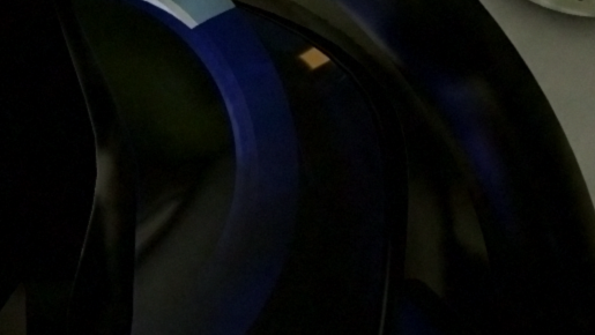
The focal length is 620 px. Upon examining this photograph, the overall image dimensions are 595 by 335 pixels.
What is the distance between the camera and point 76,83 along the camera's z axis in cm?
13.6

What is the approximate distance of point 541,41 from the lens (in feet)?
0.668

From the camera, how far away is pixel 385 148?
10.3 centimetres

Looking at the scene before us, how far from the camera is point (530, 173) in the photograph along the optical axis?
9.2cm

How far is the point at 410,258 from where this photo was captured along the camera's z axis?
142mm

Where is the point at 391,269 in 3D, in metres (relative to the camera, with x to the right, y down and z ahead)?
(0.015, 0.017, 0.109)

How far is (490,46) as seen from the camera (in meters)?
0.086

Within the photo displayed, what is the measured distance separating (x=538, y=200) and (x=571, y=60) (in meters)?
0.130

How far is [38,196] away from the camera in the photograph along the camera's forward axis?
0.137 m

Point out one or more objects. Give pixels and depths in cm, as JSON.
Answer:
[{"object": "sunglasses", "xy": [227, 153], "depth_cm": 10.0}]

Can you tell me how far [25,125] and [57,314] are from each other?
0.043 m

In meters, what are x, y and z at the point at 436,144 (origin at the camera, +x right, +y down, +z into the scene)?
(0.022, -0.004, 0.107)

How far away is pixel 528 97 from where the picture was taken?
0.289ft
